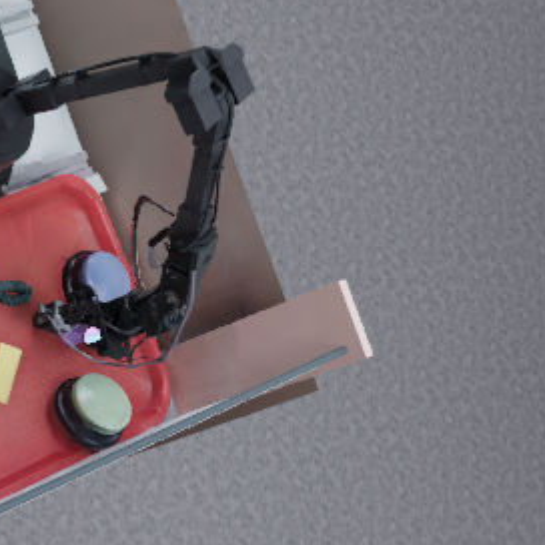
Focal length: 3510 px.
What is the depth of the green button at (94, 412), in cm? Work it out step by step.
Actual size ≈ 8.8 cm
Opposite edges: (64, 381), (119, 437)
Size in pixels = √((119 − 64)² + (437 − 381)²) = 78 px
Distance from the camera = focal length × actual size ÷ size in pixels = 3510 × 8.8 ÷ 78 = 396.0 cm
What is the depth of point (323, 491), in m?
5.300
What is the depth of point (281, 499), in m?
5.226
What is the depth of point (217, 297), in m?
3.975
